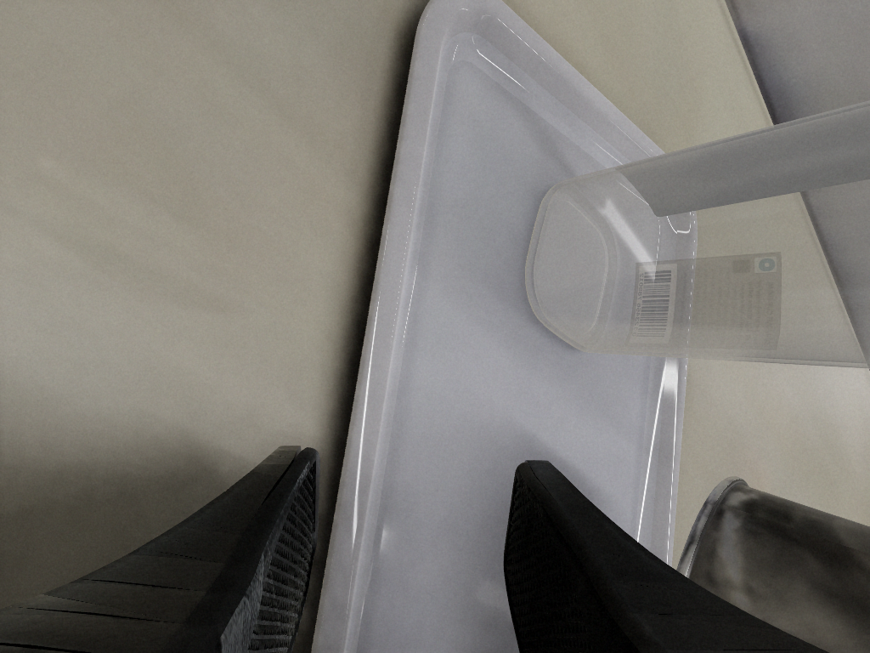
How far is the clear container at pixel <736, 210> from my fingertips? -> Roughly 120 mm.
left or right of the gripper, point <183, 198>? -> Left, no doubt.
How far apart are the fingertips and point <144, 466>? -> I estimate 60 mm.
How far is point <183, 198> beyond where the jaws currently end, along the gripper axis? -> 44 mm from the fingertips.
